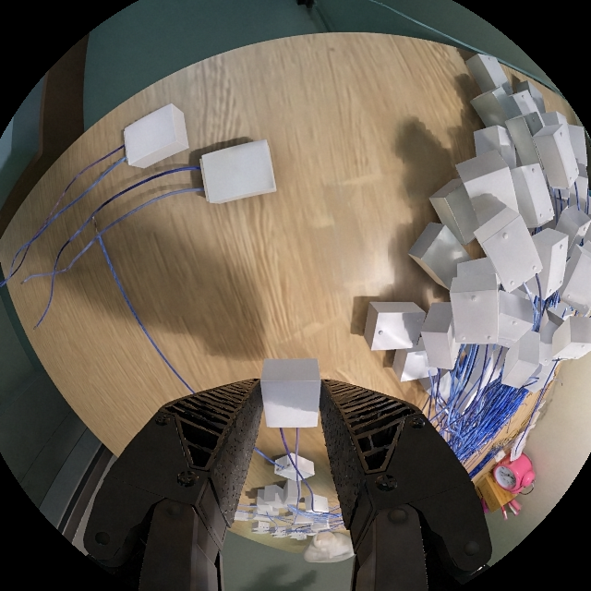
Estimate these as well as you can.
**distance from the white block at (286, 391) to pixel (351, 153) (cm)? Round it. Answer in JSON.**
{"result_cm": 12}

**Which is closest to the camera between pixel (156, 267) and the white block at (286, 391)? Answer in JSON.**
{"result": "white block at (286, 391)"}

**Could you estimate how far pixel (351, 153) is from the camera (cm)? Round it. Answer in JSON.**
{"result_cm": 10}

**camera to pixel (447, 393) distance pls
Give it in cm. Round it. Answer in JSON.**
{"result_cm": 15}

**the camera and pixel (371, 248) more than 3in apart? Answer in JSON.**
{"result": true}

